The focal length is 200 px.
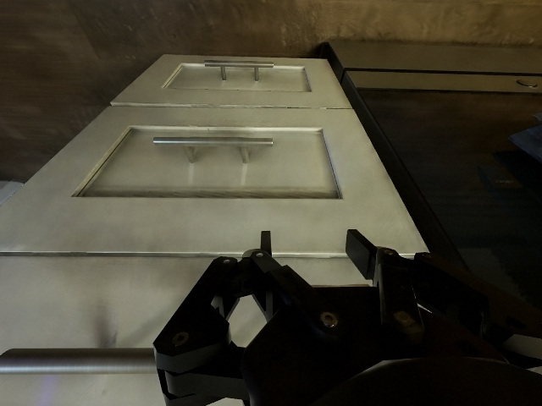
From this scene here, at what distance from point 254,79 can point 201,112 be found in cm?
19.6

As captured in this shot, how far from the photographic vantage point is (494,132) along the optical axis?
0.303 metres

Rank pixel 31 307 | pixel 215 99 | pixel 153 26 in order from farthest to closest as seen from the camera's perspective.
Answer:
pixel 153 26
pixel 215 99
pixel 31 307

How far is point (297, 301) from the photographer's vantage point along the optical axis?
0.245 ft

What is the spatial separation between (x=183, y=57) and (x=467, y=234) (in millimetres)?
689

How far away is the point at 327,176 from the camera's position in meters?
0.269

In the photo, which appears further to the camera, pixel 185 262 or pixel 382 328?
pixel 185 262

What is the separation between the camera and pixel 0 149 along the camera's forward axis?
0.937m

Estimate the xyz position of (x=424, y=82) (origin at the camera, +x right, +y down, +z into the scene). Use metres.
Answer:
(0.319, -0.250, 0.413)

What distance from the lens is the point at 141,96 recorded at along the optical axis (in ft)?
1.257

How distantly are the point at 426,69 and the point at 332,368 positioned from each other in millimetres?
638

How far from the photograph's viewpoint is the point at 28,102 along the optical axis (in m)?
0.767

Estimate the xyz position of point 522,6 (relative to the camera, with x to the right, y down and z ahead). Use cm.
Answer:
(69.6, -54.6, 55.2)

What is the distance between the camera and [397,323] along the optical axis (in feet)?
0.216

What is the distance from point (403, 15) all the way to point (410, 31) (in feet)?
0.172

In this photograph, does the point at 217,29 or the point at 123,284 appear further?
the point at 217,29

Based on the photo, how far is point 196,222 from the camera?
8.23 inches
